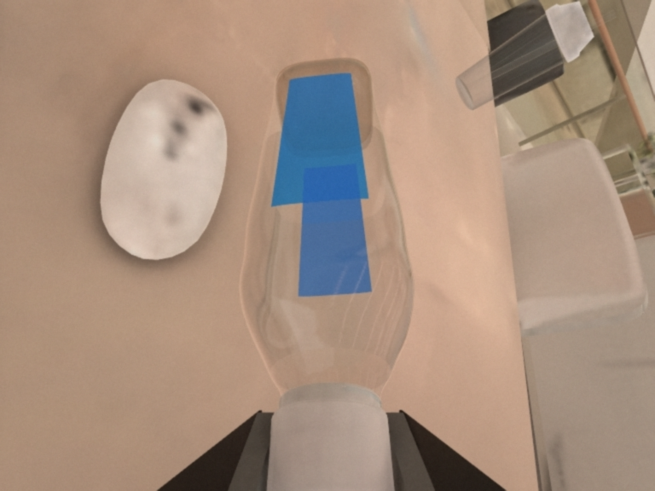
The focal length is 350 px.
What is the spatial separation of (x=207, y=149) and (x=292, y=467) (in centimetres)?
17.7

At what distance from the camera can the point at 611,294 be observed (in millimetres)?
618

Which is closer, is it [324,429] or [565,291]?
[324,429]

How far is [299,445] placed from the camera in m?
0.081

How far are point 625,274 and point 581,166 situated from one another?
274 mm

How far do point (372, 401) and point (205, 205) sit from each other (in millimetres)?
147

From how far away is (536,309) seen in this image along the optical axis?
2.231ft

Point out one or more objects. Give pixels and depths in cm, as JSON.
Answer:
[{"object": "clear bottle", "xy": [323, 233], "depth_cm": 10.7}, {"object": "white computer mouse", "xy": [170, 163], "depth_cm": 18.6}]

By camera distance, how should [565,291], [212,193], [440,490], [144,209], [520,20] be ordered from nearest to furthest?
[440,490]
[144,209]
[212,193]
[565,291]
[520,20]

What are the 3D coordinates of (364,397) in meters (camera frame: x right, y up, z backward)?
(0.010, -0.040, -0.092)

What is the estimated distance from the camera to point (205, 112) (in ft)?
0.702

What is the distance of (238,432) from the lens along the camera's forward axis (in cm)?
9.5

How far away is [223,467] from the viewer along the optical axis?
0.081m

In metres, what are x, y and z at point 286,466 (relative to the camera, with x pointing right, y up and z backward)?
(-0.009, -0.051, -0.080)

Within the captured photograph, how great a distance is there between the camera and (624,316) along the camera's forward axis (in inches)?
23.16

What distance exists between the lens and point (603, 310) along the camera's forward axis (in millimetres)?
606

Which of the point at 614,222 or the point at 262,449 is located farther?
the point at 614,222

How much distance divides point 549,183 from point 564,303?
30.2cm
